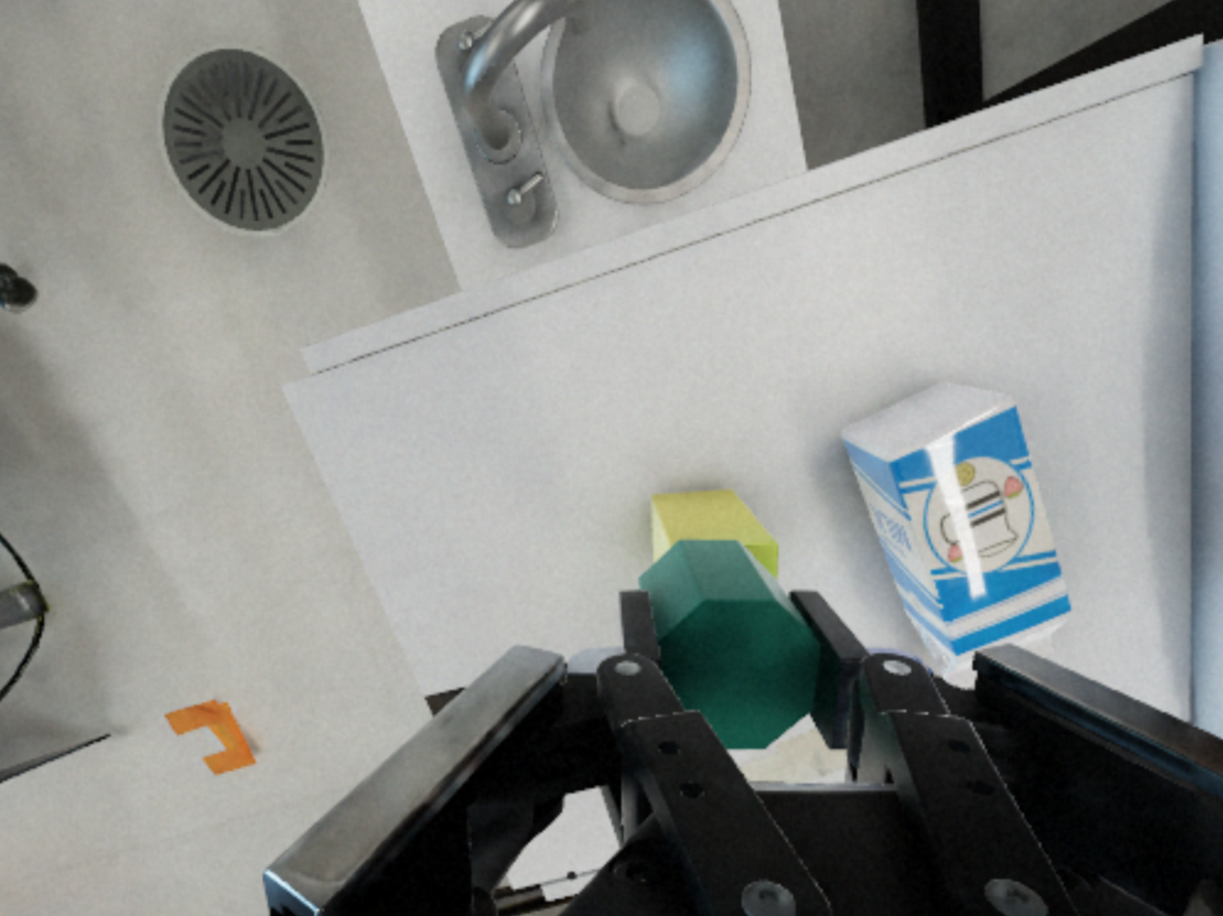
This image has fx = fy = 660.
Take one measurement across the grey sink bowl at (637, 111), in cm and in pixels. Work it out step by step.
Real span ≈ 16.3 cm
Opposite edges: (540, 78), (751, 78)
Apparent span = 751 − 540 = 211 px
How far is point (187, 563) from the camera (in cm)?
112.6
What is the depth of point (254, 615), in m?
1.161
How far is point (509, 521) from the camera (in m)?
0.243
